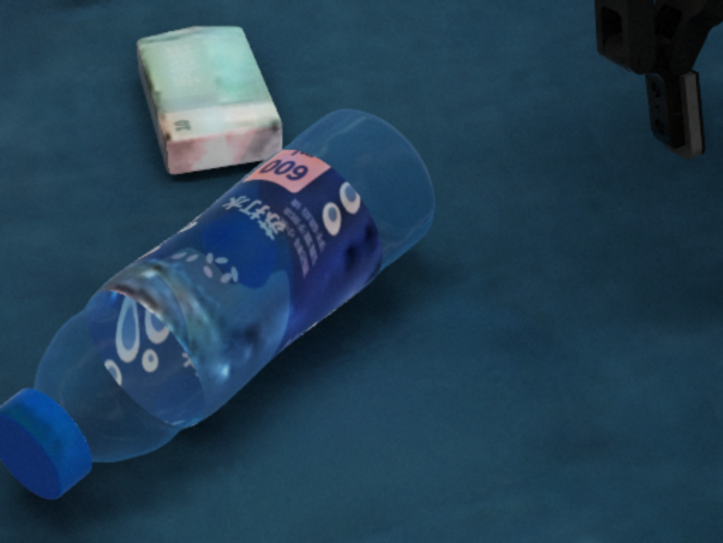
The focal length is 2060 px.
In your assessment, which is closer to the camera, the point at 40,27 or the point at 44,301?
the point at 44,301

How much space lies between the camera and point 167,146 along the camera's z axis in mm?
929

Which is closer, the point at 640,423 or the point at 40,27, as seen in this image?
the point at 640,423

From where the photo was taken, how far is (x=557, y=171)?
0.95m

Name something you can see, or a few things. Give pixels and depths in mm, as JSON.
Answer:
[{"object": "blue bottle", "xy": [33, 446], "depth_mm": 770}]

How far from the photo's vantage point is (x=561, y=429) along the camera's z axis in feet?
2.75

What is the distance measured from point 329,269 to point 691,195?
0.20 metres

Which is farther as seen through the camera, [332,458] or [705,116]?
[705,116]

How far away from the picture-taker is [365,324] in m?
0.88

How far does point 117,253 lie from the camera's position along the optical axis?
908 mm

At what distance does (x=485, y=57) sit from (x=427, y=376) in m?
0.21

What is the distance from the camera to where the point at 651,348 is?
0.87 m

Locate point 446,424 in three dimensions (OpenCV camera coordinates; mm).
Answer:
(35, 63, 840)

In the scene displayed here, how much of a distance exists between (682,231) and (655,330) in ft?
0.21

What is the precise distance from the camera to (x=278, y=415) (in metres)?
0.84

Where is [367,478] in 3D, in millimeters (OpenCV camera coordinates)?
(3, 82, 820)

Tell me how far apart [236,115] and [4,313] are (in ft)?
0.47

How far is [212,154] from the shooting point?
3.078 feet
